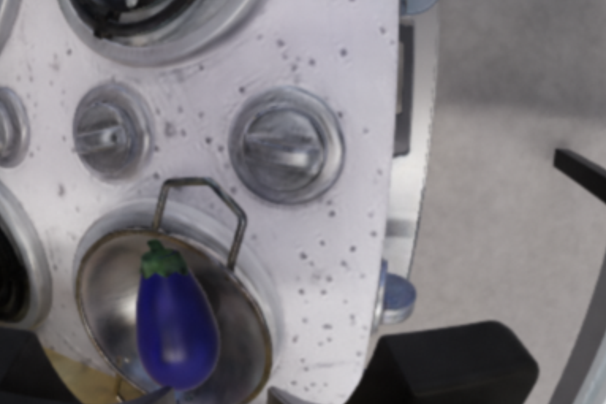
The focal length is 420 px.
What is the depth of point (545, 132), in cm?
64.9
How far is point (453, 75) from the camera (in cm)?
68.9
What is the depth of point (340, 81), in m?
0.175
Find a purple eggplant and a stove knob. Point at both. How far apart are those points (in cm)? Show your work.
Purple eggplant: at (166, 298), depth ≈ 16.4 cm
Stove knob: at (285, 154), depth ≈ 16.8 cm
Gap in the image plane ≈ 7.6 cm
Depth gap = 16.8 - 16.4 = 0.4 cm
Straight-line distance = √(gap in the image plane² + depth gap²) = √(7.6² + 0.4²) = 7.6 cm
